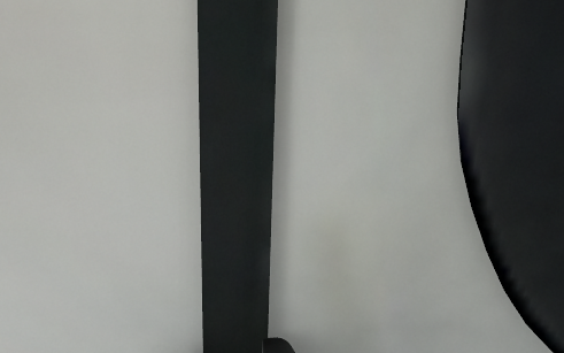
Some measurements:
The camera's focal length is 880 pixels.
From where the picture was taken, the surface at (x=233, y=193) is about 9.8 cm away.
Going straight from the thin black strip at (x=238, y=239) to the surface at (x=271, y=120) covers 1.6 cm.
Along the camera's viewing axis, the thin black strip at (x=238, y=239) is 10.1 cm out.
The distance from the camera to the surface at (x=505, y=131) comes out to 9.4 cm.
